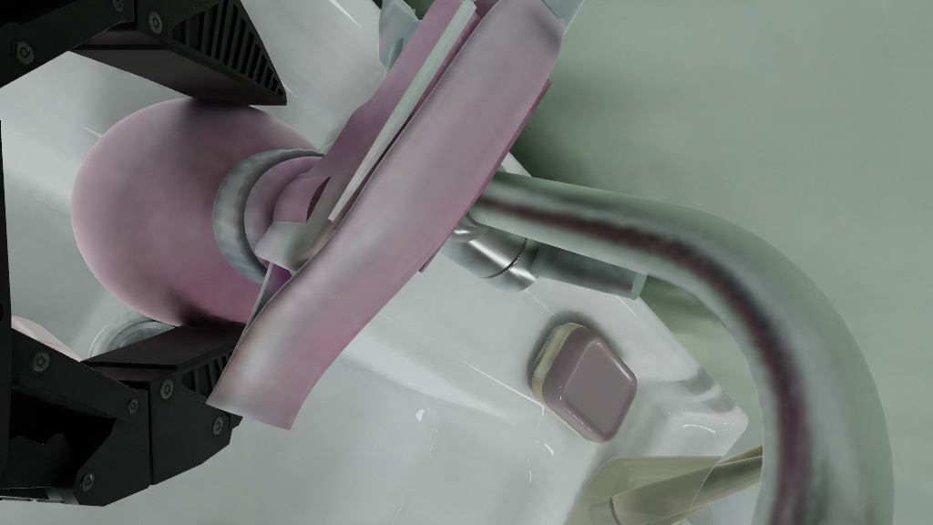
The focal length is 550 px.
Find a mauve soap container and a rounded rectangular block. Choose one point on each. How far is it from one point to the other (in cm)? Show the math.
Mauve soap container: pixel (581, 382), depth: about 42.4 cm
Rounded rectangular block: pixel (552, 352), depth: about 42.5 cm
Offset in the image plane: about 3.2 cm
Depth offset = 42.5 - 42.4 = 0.1 cm
Distance = sqrt(offset in the image plane^2 + depth offset^2) = sqrt(3.2^2 + 0.1^2) = 3.2 cm
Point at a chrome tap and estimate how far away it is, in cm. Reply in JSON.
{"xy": [785, 342], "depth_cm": 11.9}
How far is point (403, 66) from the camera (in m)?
0.094
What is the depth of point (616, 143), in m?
0.449
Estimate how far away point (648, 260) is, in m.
0.156
